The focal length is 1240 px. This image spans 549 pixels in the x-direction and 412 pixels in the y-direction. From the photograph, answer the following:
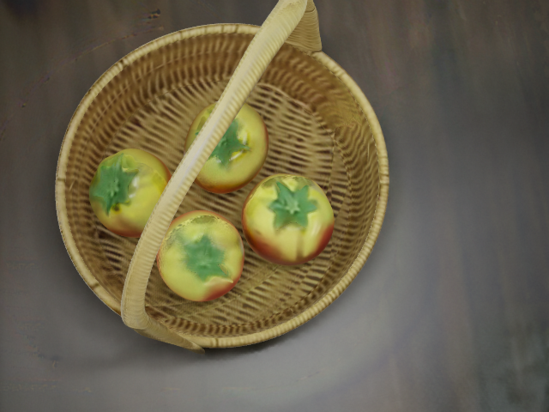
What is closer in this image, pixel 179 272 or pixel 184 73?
pixel 179 272

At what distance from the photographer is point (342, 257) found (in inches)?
39.42

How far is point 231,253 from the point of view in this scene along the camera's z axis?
3.109 feet

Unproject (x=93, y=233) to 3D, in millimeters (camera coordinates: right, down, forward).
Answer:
(-146, 22, 1001)

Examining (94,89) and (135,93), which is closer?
(94,89)

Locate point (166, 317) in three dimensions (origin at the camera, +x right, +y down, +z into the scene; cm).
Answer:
(-8.6, 8.9, 99.2)

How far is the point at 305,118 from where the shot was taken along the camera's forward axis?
102.1 centimetres

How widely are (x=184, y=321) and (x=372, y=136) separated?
0.696ft

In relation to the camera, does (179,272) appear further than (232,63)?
No

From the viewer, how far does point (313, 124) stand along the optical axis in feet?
3.347

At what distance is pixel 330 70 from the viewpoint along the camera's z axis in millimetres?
952

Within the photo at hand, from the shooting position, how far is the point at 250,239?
966mm

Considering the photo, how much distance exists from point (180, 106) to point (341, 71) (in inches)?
5.84

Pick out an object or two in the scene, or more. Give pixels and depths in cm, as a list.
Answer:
- yellow red tomato [293, 216]: 94.8 cm

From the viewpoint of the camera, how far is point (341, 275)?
0.961m

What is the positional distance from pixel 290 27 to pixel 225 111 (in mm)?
76

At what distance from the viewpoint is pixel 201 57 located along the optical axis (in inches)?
39.11

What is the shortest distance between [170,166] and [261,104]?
0.091 m
